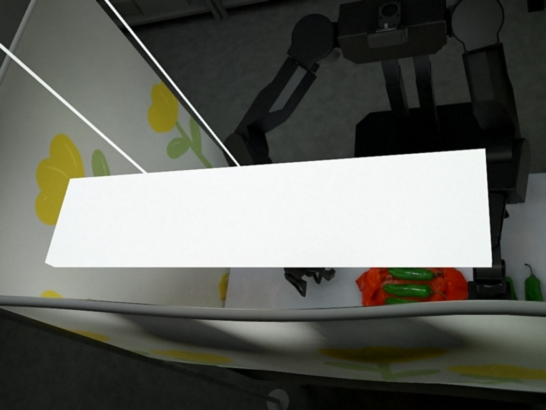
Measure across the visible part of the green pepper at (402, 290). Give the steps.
Physical span ≈ 14.9 cm
Edge pixels: (383, 290), (438, 291)
Span in the image = √((438 − 383)² + (291 − 290)²) = 55 px
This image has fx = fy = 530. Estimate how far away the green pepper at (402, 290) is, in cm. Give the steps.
Distance from the camera = focal length × physical span ÷ span in the image = 530 × 14.9 ÷ 55 = 143.6 cm
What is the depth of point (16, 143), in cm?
100.3
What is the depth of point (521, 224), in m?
1.488
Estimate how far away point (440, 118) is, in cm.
226.7
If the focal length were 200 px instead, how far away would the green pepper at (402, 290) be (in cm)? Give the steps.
Distance from the camera = focal length × physical span ÷ span in the image = 200 × 14.9 ÷ 55 = 54.2 cm
